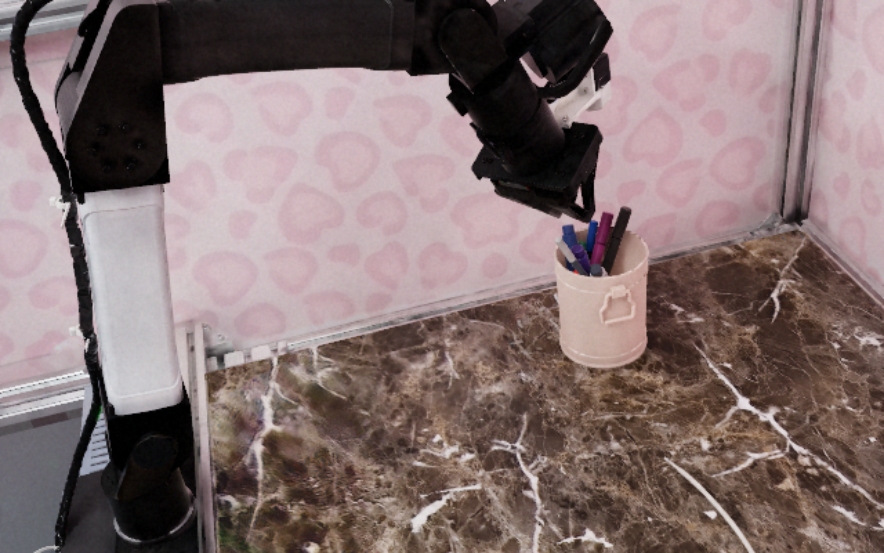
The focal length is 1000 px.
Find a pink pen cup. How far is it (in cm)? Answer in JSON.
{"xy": [594, 339], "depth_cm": 99.9}
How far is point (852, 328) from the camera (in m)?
1.03
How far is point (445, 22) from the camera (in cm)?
71.1
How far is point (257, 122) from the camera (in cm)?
105.6
